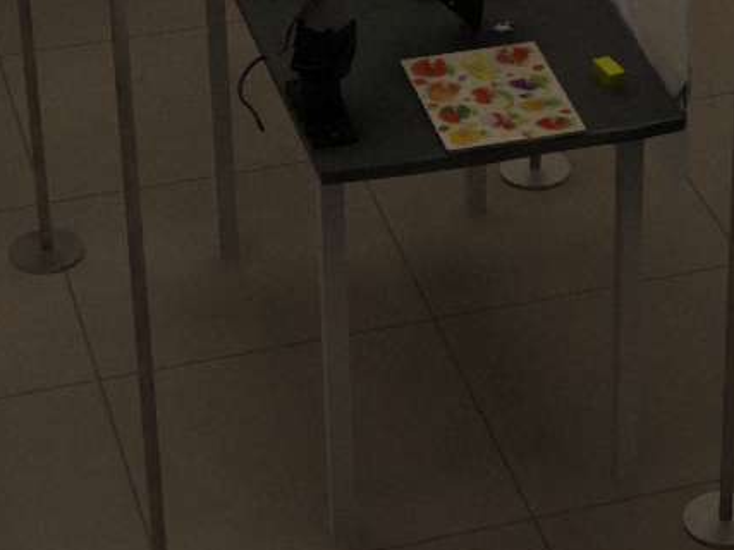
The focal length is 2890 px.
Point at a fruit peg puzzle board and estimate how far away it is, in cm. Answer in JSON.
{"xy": [439, 126], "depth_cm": 438.5}
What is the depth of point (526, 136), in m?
4.366
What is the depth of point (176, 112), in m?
5.859
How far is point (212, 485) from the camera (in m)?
4.796
